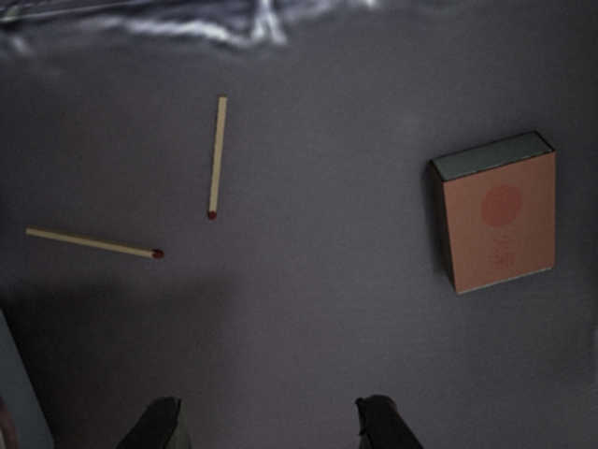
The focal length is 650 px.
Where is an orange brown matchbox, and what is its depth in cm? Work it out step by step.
Position in the image: (511, 218)
Opposite edges: (438, 228), (554, 196)
Size in the image = √((554 - 438)² + (228 - 196)²) = 120 px
Real size ≈ 3.8 cm
Depth = focal length × real size / size in the image = 650 × 3.8 / 120 = 20.6 cm
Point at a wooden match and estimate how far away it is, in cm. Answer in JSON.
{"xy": [221, 111], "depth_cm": 18.4}
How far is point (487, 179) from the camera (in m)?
0.20
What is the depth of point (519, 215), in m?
0.21
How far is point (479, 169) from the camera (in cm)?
19.5
